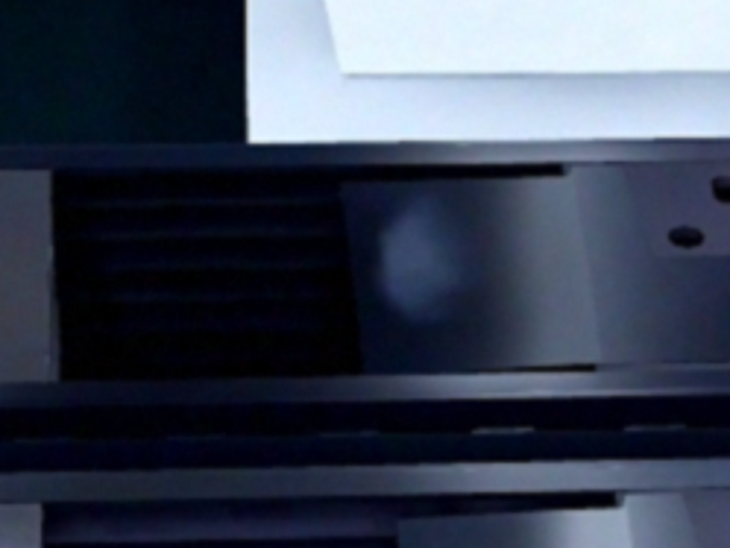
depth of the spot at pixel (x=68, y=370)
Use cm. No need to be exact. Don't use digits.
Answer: seventy-three centimetres
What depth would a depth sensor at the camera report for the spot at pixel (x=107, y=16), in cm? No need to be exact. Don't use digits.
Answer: two hundred twenty-four centimetres
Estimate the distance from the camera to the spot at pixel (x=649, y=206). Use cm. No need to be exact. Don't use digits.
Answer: sixty-nine centimetres
